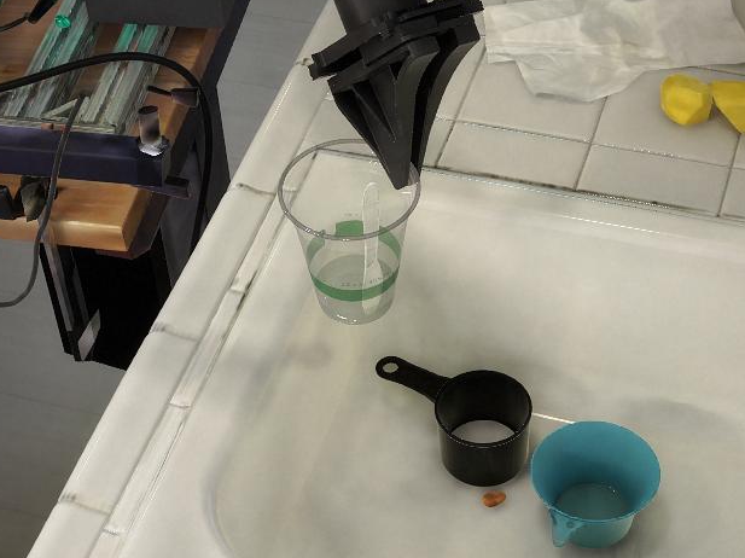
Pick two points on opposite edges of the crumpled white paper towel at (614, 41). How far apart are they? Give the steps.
Physical size ≈ 21.5 cm
Opposite edges: (487, 61), (740, 23)
Size in pixels = √((740 − 487)² + (61 − 23)²) = 256 px
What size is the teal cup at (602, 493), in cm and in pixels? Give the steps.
Physical size ≈ 9.6 cm
Opposite edges: (577, 421), (618, 540)
Size in pixels = √((618 − 577)² + (540 − 421)²) = 126 px
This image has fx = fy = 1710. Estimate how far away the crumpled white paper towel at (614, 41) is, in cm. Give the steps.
Depth = focal length × physical size ÷ size in pixels = 1710 × 21.5 ÷ 256 = 143.6 cm
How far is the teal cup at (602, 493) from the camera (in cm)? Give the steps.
Depth = focal length × physical size ÷ size in pixels = 1710 × 9.6 ÷ 126 = 130.3 cm
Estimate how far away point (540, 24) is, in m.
1.442
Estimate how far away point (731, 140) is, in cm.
134.2
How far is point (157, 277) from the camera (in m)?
2.003
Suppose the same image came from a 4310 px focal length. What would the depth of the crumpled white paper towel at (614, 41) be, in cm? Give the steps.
Depth = focal length × physical size ÷ size in pixels = 4310 × 21.5 ÷ 256 = 362.0 cm
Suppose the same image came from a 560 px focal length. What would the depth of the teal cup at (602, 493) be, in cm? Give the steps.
Depth = focal length × physical size ÷ size in pixels = 560 × 9.6 ÷ 126 = 42.7 cm
